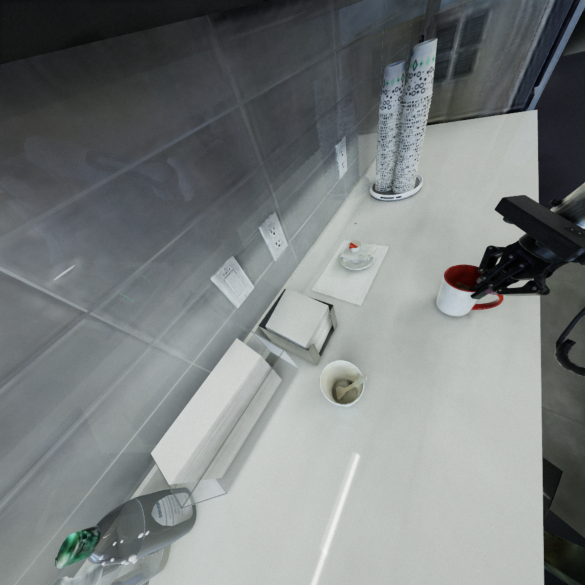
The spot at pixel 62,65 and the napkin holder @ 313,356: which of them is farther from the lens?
napkin holder @ 313,356
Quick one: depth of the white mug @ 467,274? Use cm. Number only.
49.0
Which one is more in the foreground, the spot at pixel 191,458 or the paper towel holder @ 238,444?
spot at pixel 191,458
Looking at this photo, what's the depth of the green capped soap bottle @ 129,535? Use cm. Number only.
30.6
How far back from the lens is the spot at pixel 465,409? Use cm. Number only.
40.4
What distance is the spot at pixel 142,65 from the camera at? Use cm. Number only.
23.9
